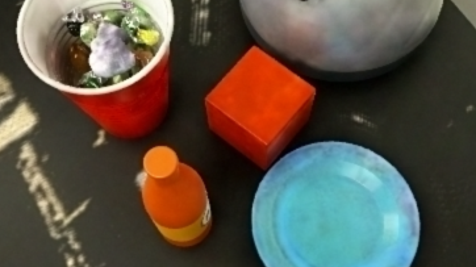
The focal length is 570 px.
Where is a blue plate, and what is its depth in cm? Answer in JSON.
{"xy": [308, 240], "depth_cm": 33.9}
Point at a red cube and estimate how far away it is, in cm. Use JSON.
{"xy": [258, 124], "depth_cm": 32.4}
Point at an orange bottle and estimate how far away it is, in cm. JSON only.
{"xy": [186, 213], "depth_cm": 28.5}
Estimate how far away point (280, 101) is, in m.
0.33
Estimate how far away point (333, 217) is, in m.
0.34
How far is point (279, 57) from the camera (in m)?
0.37
